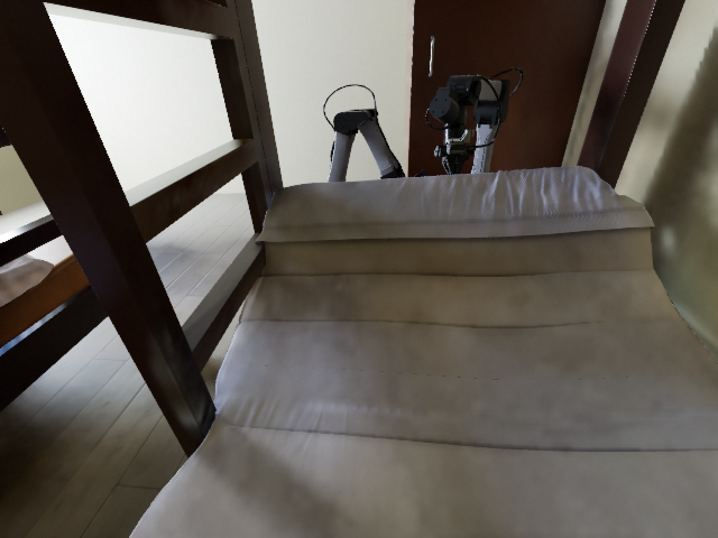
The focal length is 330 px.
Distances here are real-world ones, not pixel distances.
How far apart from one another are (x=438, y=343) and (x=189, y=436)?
50.7 centimetres

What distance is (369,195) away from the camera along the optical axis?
0.870 meters

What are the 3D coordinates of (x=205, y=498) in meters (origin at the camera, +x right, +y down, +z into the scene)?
(-0.224, 0.336, 0.484)

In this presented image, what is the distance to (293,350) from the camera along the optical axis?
28.57 inches

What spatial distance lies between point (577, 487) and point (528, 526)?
0.110 metres

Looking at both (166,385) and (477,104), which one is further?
(477,104)

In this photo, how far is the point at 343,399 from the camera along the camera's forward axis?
63.6 centimetres

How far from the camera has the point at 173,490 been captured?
491 mm

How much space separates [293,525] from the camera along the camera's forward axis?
458mm

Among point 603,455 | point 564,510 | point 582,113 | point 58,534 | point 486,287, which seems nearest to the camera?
point 564,510

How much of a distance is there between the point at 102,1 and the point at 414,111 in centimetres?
115.7

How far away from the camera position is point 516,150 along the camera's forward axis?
1380mm

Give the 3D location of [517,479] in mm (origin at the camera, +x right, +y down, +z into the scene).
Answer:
(249, 330, 520)

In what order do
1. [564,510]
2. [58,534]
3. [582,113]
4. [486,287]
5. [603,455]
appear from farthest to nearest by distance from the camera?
[582,113] > [58,534] > [486,287] > [603,455] > [564,510]

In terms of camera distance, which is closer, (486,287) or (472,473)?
(472,473)

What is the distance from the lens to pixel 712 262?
2.386ft

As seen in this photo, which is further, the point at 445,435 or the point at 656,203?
the point at 656,203

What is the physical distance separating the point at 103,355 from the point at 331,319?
1248 millimetres

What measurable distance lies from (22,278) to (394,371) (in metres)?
1.022

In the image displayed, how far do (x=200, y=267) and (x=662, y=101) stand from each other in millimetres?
2181

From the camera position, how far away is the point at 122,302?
1.373 feet

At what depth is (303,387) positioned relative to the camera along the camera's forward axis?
0.656 m

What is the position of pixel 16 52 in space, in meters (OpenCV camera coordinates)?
(-0.292, -0.185, 0.281)
